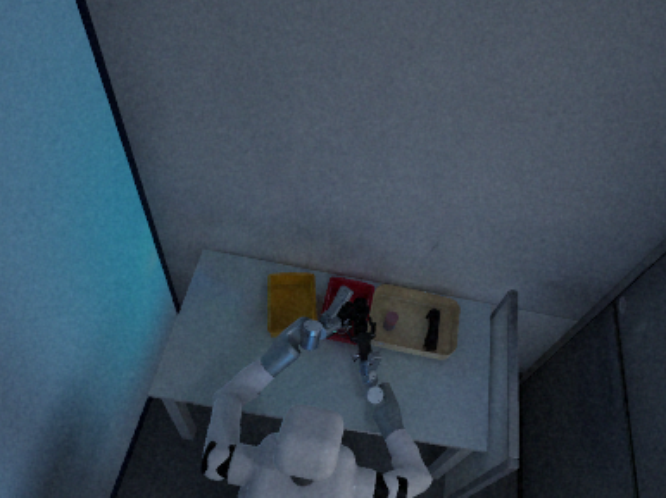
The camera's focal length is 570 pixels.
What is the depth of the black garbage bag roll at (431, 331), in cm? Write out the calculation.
Physical span ≈ 17.1 cm
Endpoints: (429, 349), (434, 308)
Span in the image = √((434 − 429)² + (349 − 308)²) = 41 px
Depth = focal length × physical span / span in the image = 570 × 17.1 / 41 = 237.7 cm
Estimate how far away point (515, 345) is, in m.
2.055
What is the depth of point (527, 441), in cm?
275.1
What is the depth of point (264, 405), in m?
2.009
